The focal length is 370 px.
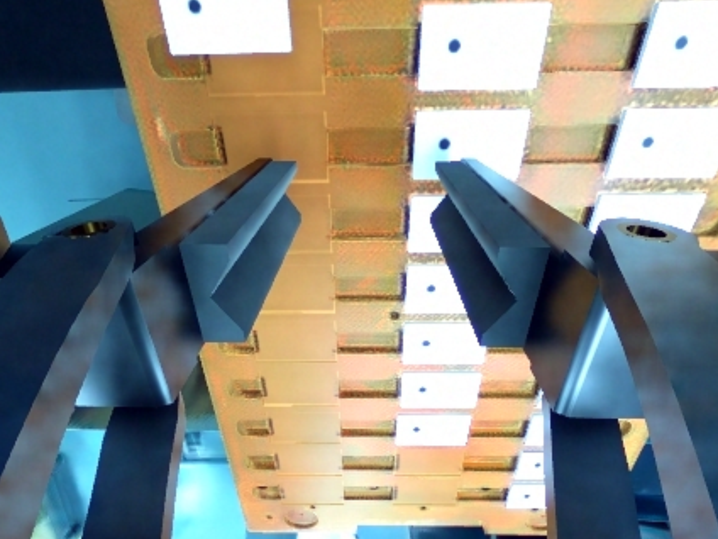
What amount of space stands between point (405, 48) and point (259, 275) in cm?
8.3

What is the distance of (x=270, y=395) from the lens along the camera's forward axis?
0.172 metres

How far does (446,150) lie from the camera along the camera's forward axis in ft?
0.390

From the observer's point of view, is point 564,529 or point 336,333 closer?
point 564,529

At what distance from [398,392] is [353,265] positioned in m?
0.070

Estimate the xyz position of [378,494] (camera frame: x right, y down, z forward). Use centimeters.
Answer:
(1.1, 13.1, 21.2)

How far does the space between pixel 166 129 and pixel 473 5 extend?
0.099 m

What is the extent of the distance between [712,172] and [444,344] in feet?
0.353

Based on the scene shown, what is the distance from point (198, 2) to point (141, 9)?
18 millimetres

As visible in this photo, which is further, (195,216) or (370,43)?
(370,43)

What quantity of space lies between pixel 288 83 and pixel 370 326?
0.094 metres

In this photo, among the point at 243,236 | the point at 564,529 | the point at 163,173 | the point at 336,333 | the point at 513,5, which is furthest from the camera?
the point at 336,333

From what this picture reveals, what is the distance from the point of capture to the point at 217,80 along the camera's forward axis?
11.1cm

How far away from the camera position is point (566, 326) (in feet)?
0.165

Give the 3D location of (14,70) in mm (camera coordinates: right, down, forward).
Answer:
(-328, -189, 343)

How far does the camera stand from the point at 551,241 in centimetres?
5.5

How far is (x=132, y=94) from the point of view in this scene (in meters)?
0.112

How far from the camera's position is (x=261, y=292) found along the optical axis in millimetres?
75

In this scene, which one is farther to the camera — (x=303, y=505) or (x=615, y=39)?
(x=303, y=505)

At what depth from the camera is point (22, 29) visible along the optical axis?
1.136ft

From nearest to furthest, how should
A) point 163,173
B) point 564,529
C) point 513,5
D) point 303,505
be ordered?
point 564,529 < point 513,5 < point 163,173 < point 303,505

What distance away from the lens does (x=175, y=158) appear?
0.403ft

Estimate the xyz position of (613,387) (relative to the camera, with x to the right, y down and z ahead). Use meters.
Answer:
(0.034, 0.016, 0.050)
